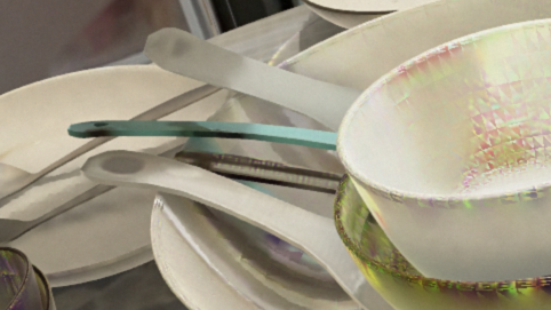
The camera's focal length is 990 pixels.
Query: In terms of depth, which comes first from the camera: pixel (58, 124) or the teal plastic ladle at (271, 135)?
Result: It's the teal plastic ladle at (271, 135).
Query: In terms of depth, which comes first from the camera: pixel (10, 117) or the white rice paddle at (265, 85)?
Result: It's the white rice paddle at (265, 85).
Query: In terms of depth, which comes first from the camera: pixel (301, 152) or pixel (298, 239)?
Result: It's pixel (298, 239).
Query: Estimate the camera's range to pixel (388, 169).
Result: Close to 31.4 cm.
